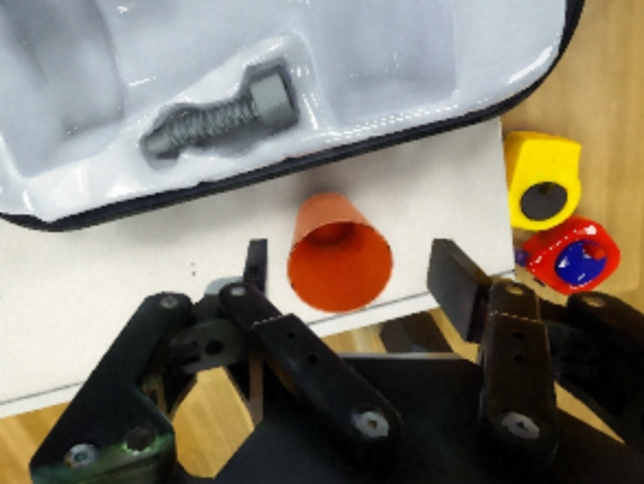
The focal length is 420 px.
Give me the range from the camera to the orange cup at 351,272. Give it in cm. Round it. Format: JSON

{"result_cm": 19}

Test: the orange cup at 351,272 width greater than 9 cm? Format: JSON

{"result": false}

